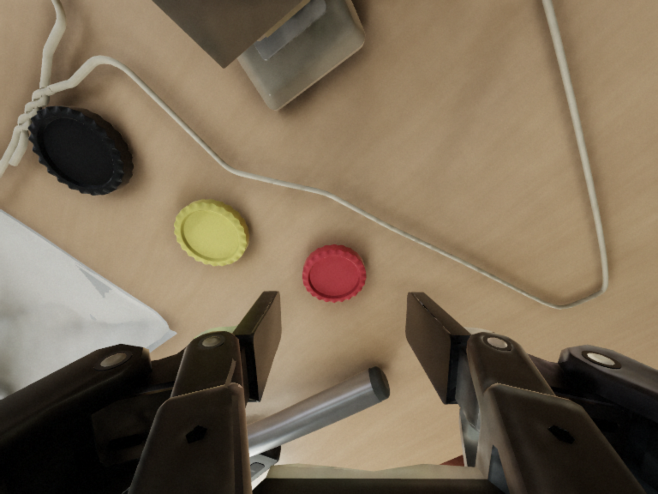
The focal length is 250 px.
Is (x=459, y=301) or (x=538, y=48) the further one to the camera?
(x=459, y=301)

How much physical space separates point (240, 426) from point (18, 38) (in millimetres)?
140

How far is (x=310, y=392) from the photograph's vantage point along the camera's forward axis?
18.0 cm

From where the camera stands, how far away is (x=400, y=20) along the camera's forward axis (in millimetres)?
80

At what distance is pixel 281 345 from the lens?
0.155 metres

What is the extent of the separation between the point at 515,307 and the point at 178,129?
190 millimetres

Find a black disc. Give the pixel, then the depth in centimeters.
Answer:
[84,137], 9.1 centimeters

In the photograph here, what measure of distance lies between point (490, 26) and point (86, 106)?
146 millimetres

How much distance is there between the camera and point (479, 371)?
49mm

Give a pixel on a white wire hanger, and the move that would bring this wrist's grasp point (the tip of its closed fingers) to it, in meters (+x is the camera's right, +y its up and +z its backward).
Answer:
[14,147], offset (-0.125, 0.064, 0.016)

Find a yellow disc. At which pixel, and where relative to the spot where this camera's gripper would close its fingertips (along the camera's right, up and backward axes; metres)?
(223, 242), offset (-0.055, 0.029, -0.005)

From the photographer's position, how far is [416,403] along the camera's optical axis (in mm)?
188

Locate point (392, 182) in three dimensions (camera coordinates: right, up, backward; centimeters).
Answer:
(2.8, 2.8, -10.6)

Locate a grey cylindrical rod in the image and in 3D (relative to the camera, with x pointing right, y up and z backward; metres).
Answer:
(311, 416), at (-0.011, -0.107, -0.155)

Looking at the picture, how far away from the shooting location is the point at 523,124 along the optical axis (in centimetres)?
9.5

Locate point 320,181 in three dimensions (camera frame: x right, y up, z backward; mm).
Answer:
(-4, 28, -106)

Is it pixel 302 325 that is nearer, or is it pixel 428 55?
pixel 428 55

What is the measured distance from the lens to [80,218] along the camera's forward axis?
0.370 feet

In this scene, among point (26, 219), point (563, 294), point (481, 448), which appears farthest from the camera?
point (563, 294)

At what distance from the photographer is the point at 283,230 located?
11.7 centimetres

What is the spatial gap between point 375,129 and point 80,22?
10.4cm
